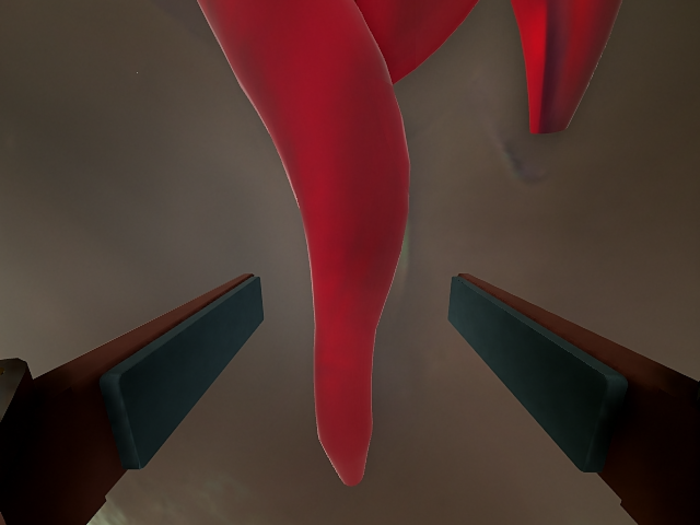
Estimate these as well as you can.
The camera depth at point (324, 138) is 11 centimetres.
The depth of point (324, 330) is 15 centimetres.
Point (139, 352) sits 4 centimetres from the camera.
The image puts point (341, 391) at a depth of 15 centimetres.
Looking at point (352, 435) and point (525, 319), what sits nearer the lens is point (525, 319).
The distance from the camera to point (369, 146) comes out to 11 centimetres.
